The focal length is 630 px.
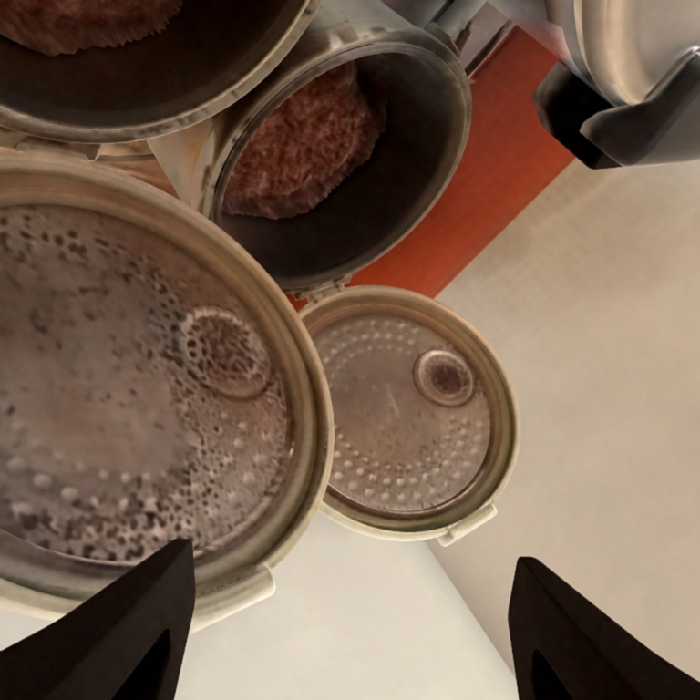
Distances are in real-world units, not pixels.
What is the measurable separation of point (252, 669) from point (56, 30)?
0.47 meters

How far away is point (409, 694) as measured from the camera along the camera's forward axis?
0.59 meters

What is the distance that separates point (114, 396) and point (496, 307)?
55.4cm

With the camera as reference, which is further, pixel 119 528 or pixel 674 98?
pixel 674 98

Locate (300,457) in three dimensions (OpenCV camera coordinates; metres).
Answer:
(-0.029, 0.061, 0.361)

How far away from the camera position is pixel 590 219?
719mm

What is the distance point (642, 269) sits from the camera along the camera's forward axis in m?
0.69

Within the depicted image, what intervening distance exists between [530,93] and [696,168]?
0.711ft

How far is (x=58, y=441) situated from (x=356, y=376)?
35.4cm

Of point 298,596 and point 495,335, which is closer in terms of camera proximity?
point 298,596

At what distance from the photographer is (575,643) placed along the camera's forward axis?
0.267 ft

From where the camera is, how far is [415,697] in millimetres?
589

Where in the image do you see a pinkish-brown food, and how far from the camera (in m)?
(249, 199), 0.627 m

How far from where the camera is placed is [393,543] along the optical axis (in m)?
0.75

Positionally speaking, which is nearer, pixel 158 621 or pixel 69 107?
pixel 158 621

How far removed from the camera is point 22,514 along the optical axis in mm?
255

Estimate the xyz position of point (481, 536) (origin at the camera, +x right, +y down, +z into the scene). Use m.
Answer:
(0.159, 0.226, 0.761)

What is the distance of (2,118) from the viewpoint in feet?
1.09
